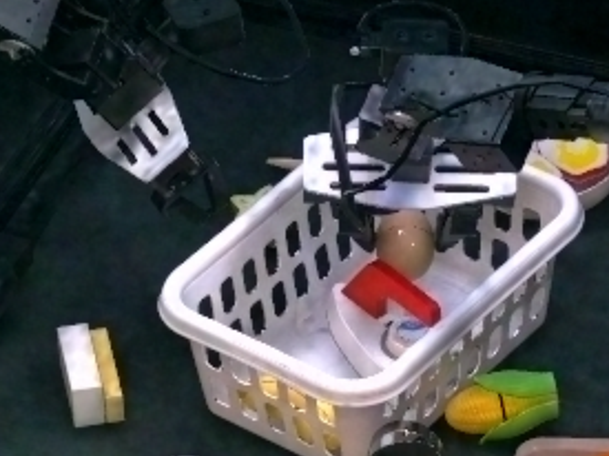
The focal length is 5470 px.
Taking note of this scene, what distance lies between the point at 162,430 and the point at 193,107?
36.9cm

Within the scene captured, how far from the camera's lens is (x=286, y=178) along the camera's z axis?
389.7 cm

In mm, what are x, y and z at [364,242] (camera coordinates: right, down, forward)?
(43, 10, 3921)

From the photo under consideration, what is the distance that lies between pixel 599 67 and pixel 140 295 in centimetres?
41.1

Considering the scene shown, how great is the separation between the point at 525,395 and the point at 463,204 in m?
0.144

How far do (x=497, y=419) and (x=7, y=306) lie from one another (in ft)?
1.237

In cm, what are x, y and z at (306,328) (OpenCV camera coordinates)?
(0.2, 7.3, 394.0)

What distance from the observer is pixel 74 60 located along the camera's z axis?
12.499 feet

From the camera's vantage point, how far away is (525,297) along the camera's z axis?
387.7 cm

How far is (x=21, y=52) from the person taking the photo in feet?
12.431

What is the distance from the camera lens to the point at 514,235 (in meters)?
3.921

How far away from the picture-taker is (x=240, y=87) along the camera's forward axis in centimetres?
416.9

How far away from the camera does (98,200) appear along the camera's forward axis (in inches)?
160.27

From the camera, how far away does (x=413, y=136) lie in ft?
12.115

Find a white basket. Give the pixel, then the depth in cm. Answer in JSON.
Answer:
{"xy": [479, 299], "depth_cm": 378.6}
